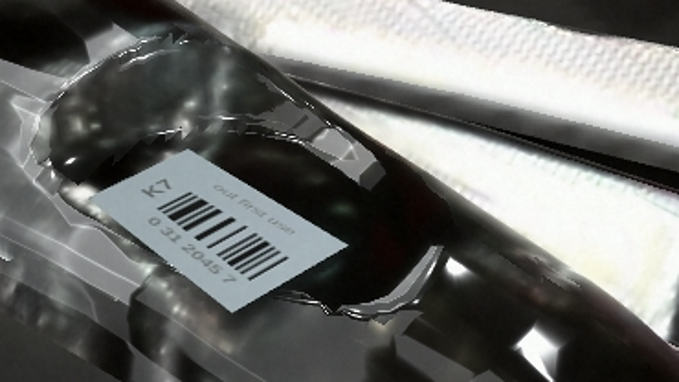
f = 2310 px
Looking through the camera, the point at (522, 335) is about 0.28 meters away.
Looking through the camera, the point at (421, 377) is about 0.28 meters away.
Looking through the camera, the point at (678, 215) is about 0.32 meters away.
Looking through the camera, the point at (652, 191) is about 0.32 meters away.
